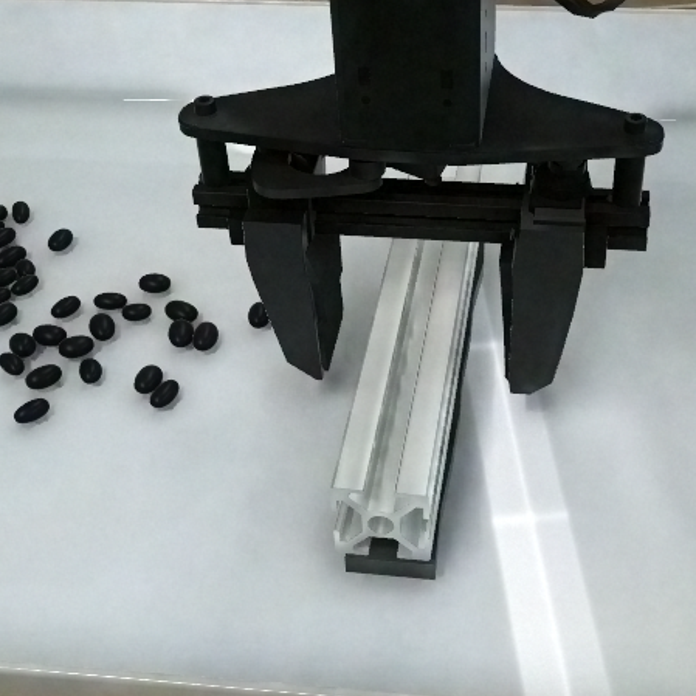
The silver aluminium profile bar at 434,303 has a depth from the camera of 28.1 centimetres.
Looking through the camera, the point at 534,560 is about 25.4 centimetres away.
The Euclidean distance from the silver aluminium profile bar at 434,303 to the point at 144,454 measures 7.6 centimetres.
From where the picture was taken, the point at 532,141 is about 24.1 centimetres away.
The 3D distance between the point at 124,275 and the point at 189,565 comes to 10.6 centimetres.
